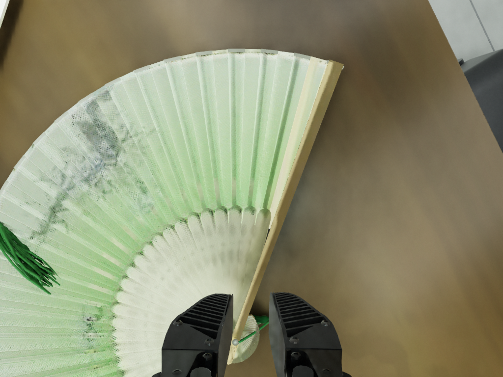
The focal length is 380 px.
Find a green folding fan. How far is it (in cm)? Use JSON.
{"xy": [8, 241], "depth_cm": 25.7}
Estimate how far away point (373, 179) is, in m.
0.277
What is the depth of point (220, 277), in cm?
25.7
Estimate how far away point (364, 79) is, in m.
0.267
